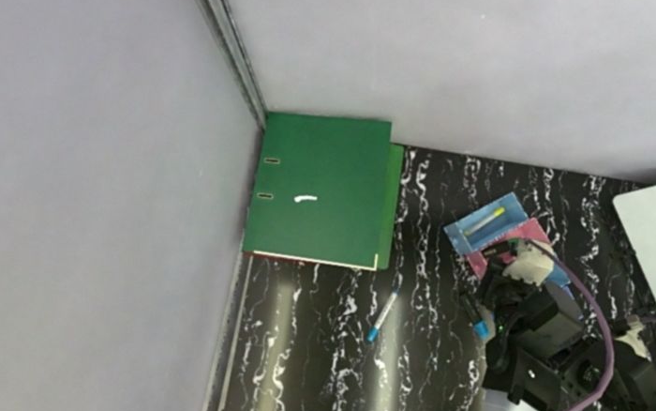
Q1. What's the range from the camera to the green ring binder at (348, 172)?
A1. 26.4 inches

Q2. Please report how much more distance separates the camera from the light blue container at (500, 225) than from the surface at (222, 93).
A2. 9.4 inches

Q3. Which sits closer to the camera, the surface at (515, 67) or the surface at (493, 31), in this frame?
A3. the surface at (493, 31)

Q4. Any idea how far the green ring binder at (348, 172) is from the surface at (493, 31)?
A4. 14.5 inches

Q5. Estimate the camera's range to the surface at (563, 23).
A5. 14.0 inches

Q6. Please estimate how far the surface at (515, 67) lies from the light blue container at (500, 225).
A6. 17.4 inches

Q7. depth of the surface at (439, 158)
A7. 31.4 inches

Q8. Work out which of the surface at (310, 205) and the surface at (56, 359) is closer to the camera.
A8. the surface at (56, 359)

